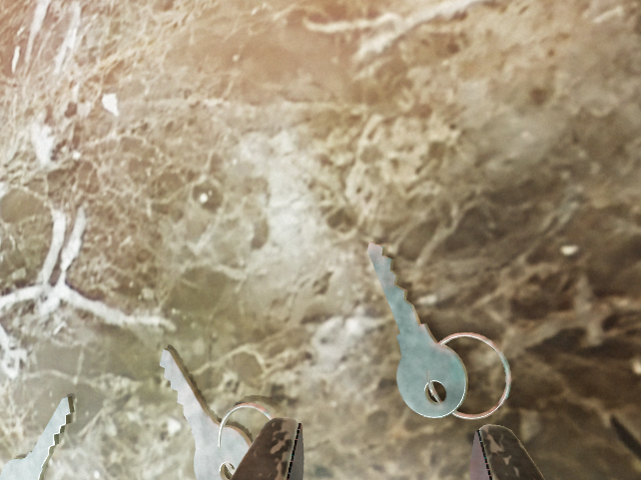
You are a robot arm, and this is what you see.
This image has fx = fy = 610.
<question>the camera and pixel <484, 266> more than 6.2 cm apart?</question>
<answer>yep</answer>
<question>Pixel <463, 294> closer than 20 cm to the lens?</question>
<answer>yep</answer>
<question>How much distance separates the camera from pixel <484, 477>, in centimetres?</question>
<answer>8.8 cm</answer>
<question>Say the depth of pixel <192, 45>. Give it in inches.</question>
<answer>6.9 in</answer>
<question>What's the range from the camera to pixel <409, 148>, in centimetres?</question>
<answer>14.2 cm</answer>
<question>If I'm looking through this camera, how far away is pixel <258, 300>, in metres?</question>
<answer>0.160 m</answer>
